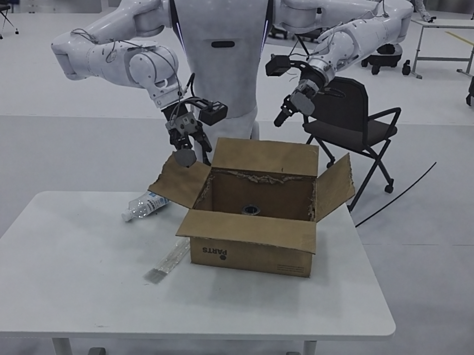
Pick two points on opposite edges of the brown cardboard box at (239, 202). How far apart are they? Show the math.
Physical span: about 42.5 cm
Endpoints: (150, 192), (329, 213)
Apparent span = sqrt((329 - 150)^2 + (213 - 192)^2) = 180 px
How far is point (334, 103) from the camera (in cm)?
247.1
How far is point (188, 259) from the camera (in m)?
1.150
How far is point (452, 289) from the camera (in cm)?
213.9
